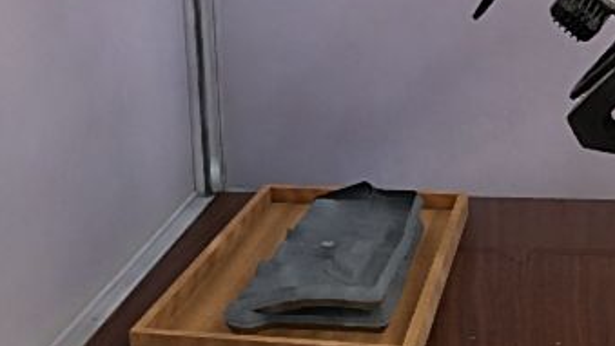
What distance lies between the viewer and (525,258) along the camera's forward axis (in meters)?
1.03

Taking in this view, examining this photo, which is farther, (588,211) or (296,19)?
(296,19)

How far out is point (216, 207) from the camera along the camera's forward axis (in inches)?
47.46

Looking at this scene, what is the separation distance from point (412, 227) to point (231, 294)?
0.17m

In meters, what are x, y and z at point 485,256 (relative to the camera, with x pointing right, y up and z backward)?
(0.161, -0.076, -1.037)

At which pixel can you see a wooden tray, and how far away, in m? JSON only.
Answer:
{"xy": [220, 243], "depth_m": 1.024}

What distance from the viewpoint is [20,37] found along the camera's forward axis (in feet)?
2.82

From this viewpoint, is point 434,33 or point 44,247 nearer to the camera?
point 44,247

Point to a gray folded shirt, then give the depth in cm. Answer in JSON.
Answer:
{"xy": [318, 258], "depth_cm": 97.8}

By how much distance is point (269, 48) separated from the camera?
1.28 metres

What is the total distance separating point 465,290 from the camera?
96.2cm

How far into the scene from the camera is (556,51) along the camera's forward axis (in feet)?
3.99

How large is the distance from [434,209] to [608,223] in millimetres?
170

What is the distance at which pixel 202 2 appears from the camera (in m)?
1.24

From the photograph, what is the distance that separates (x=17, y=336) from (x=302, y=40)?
1.736ft

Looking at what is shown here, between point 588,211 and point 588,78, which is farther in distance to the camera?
point 588,211

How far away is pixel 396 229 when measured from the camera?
1030 millimetres

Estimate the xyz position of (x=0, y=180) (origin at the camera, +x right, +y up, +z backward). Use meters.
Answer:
(-0.223, -0.005, -0.833)

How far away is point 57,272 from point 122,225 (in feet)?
0.50
